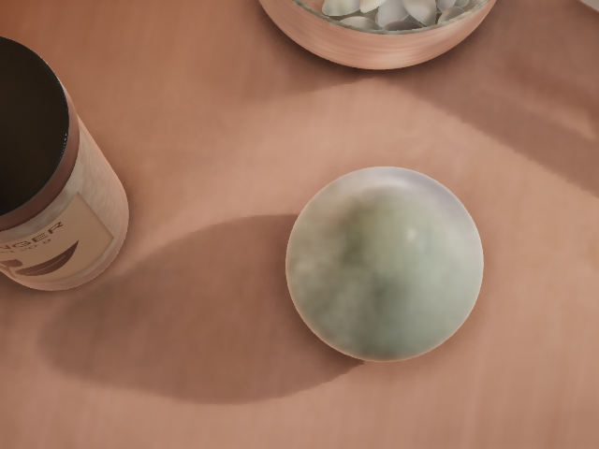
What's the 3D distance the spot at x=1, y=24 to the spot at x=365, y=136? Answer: Estimated: 11.5 cm.
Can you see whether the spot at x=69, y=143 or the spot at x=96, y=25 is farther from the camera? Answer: The spot at x=96, y=25 is the farther one.
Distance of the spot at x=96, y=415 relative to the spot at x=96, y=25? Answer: Best guess: 11.6 cm.
